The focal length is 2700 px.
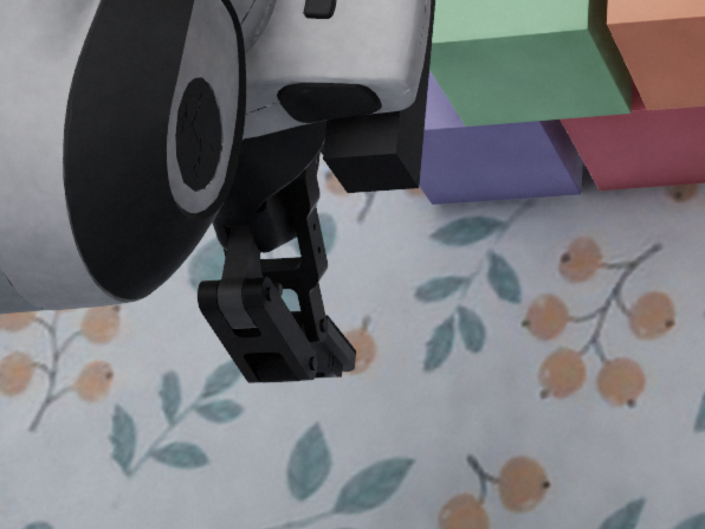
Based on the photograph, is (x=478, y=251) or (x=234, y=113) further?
(x=478, y=251)

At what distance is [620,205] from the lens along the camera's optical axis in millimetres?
1175

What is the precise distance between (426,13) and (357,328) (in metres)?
0.339

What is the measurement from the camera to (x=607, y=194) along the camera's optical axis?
117.9cm

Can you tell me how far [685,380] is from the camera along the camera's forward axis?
1129mm

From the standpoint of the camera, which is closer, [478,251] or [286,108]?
[286,108]

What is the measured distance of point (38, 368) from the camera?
48.71 inches

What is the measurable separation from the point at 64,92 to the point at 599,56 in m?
0.377

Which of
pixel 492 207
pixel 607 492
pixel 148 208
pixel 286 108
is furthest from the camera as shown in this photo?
pixel 492 207

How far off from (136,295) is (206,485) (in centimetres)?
41.6

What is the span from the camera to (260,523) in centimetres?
116.5

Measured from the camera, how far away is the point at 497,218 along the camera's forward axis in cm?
119.3

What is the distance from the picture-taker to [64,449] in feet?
3.983

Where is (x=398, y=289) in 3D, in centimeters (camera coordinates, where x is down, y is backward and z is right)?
(1.1, -119.3, 2.0)

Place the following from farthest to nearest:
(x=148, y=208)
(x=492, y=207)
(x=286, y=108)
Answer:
(x=492, y=207)
(x=286, y=108)
(x=148, y=208)

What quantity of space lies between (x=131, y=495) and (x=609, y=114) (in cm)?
27.4

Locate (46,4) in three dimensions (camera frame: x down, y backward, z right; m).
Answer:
(-0.072, -0.746, -0.085)

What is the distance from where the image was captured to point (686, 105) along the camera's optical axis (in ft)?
3.617

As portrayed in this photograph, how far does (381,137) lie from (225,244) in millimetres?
101

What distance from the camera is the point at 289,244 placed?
1.222m

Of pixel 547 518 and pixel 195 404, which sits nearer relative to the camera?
pixel 547 518

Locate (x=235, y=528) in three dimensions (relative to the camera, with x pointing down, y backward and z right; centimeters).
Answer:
(11.4, -116.8, -5.0)

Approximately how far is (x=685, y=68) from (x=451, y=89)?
97 millimetres
